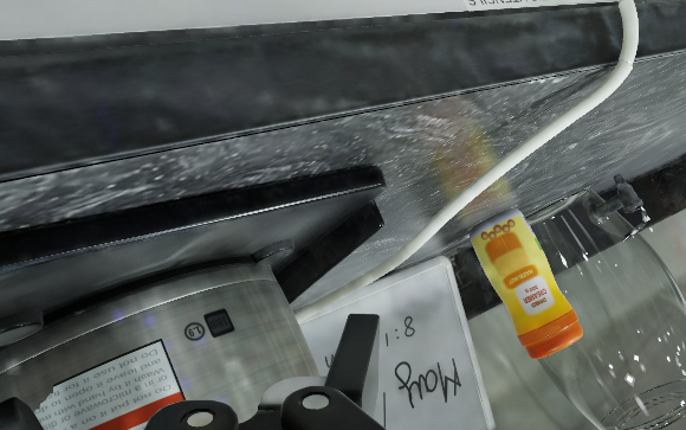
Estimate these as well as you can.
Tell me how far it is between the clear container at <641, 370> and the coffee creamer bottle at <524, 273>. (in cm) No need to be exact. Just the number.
27

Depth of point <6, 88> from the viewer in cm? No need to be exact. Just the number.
20

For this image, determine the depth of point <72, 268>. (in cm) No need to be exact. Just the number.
23

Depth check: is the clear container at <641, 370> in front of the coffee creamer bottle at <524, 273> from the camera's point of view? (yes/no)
no

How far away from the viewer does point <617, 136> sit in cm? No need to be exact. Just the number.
60

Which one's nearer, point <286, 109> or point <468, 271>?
point <286, 109>

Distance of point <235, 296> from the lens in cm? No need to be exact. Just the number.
30

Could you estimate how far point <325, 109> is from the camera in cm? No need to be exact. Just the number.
24

